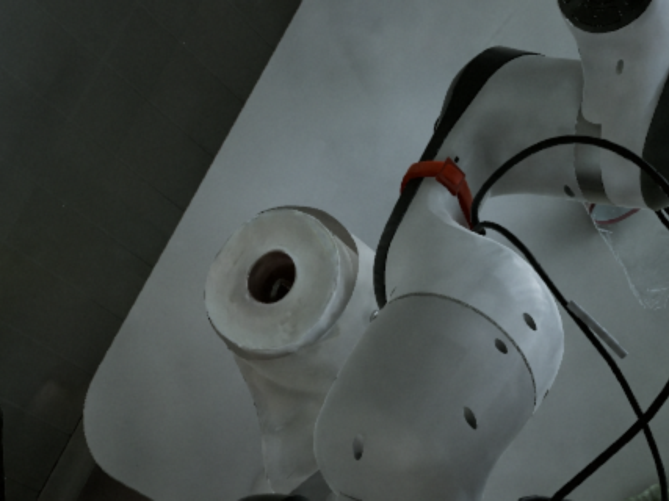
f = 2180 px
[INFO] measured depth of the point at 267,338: 1.70m.
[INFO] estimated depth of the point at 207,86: 2.89m.
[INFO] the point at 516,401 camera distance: 1.25m.
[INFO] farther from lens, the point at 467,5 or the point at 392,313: The point at 467,5.
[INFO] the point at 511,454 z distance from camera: 1.89m.
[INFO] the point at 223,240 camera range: 2.07m.
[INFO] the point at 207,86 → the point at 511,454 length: 1.12m.
